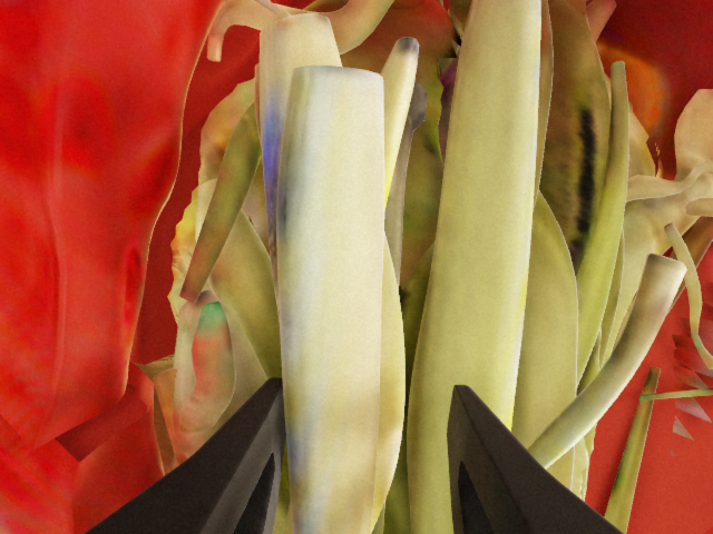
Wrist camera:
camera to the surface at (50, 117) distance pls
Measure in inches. 3.9 in.
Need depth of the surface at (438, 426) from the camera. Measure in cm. 12.9 cm.
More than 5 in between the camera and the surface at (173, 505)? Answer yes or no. No.
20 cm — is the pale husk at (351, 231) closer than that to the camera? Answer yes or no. Yes.
